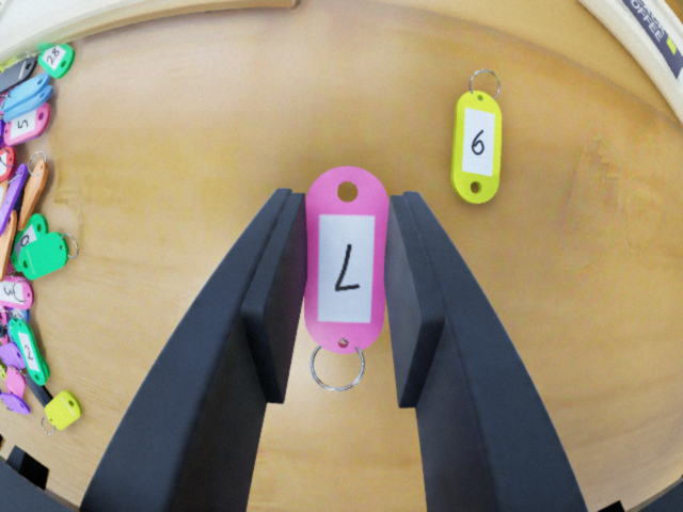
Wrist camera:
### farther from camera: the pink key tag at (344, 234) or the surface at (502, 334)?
The pink key tag at (344, 234), by depth.

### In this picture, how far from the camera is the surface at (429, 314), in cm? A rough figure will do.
Around 4 cm.

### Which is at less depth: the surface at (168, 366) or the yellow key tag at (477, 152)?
That would be the surface at (168, 366).

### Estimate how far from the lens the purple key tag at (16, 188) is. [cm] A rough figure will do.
About 11 cm.

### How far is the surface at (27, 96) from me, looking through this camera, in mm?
Roughly 105 mm.

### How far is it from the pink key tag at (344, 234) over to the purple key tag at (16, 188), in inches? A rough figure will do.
Around 8 in.

